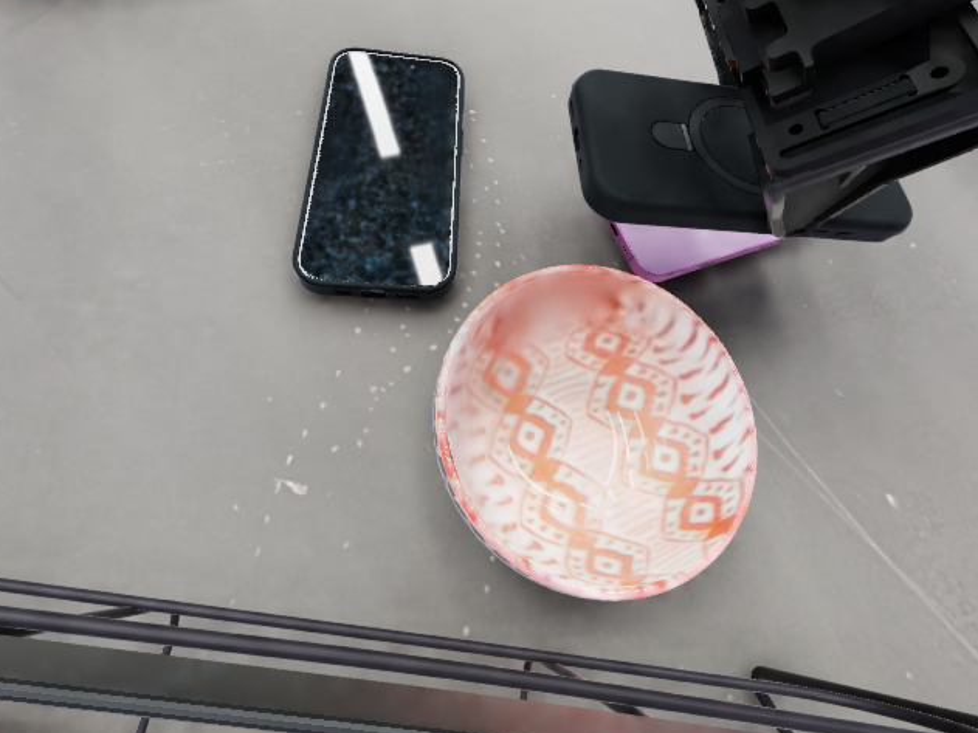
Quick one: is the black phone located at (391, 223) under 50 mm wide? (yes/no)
No.
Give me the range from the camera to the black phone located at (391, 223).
Roughly 242 mm from the viewpoint.
